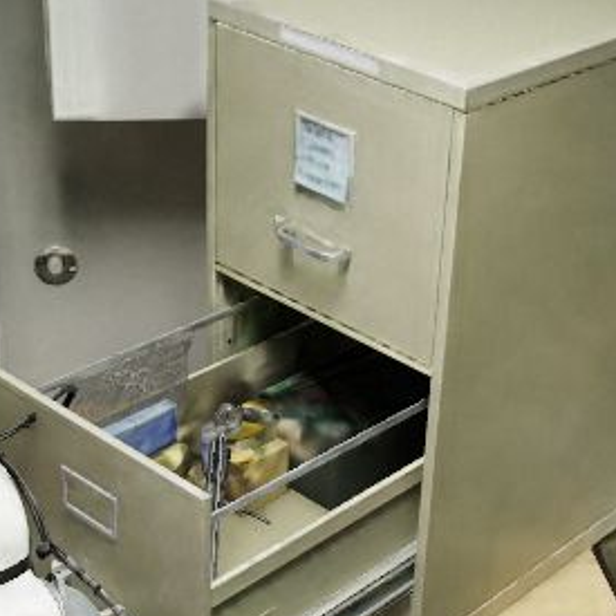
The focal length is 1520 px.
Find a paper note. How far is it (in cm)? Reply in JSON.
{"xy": [312, 169], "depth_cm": 169.2}
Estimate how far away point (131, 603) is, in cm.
161.6
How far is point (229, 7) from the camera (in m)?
1.701
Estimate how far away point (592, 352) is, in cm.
193.6
